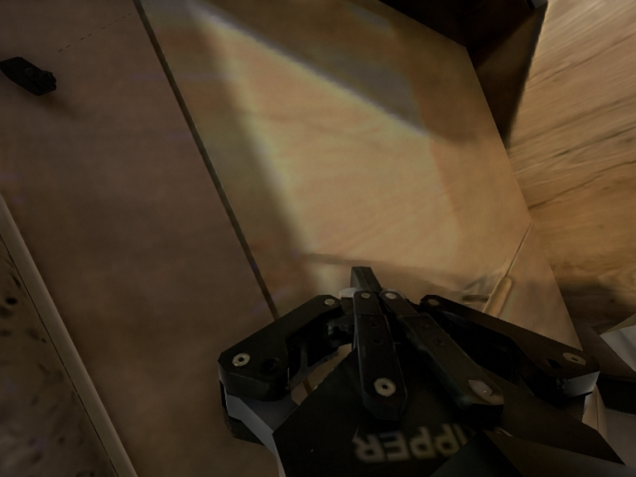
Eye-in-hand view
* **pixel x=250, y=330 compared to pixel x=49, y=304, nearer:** pixel x=49, y=304
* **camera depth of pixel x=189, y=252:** 11.6 cm
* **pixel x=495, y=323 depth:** 10.2 cm
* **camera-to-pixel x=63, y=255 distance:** 9.0 cm
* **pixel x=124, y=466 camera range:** 8.6 cm
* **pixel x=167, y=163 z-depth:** 11.9 cm
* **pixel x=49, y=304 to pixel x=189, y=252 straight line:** 4.8 cm
